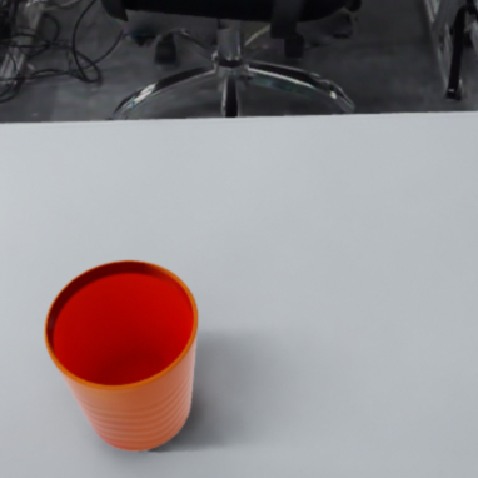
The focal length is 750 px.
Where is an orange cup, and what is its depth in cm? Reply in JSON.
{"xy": [128, 398], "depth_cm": 32.2}
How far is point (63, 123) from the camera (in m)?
0.543
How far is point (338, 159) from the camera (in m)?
0.513
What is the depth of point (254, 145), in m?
0.524
